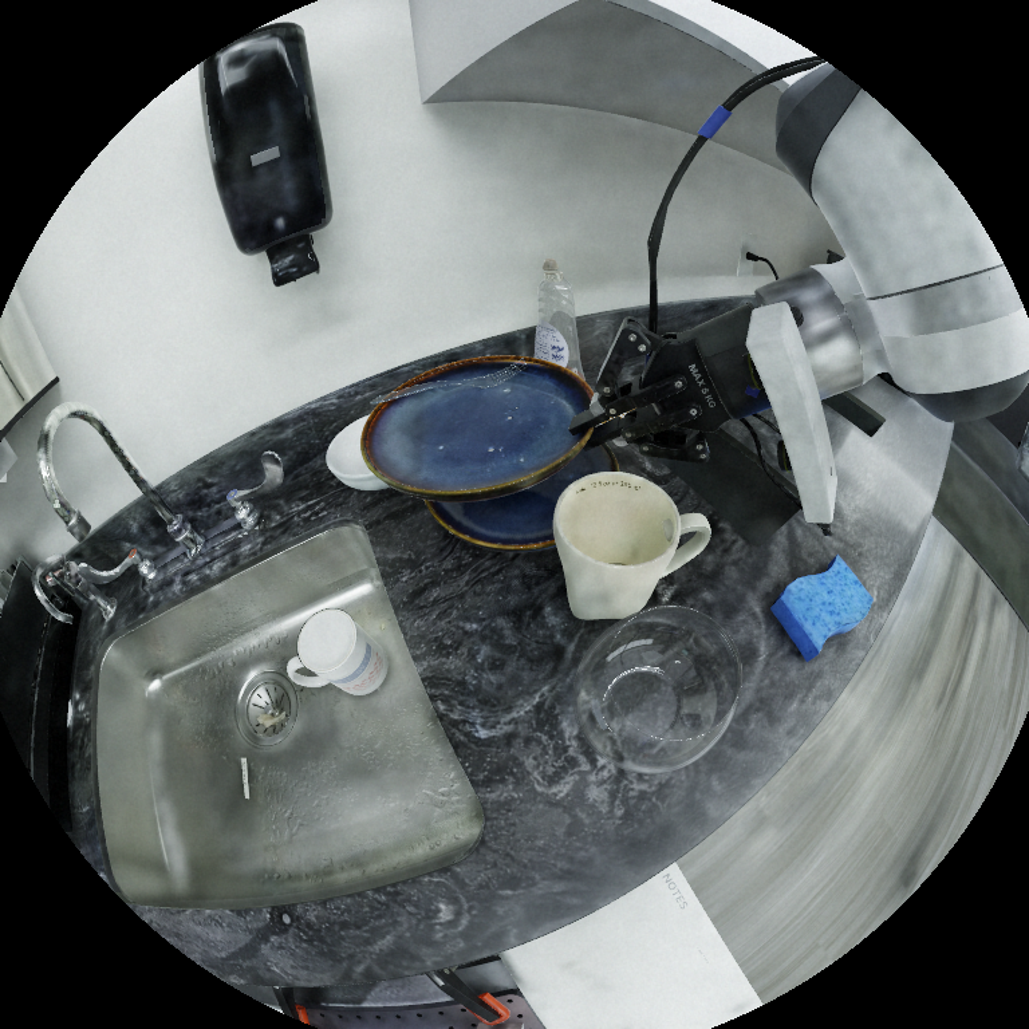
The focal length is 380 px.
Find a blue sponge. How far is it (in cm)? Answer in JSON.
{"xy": [840, 603], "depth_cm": 27.3}
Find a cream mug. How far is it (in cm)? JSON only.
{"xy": [608, 560], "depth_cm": 35.6}
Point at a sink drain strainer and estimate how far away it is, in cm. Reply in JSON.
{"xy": [276, 714], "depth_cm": 42.3}
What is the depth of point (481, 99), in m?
0.261
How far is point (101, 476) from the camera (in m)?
0.308
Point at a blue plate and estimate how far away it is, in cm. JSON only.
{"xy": [403, 436], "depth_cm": 34.8}
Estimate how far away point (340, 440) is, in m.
0.475
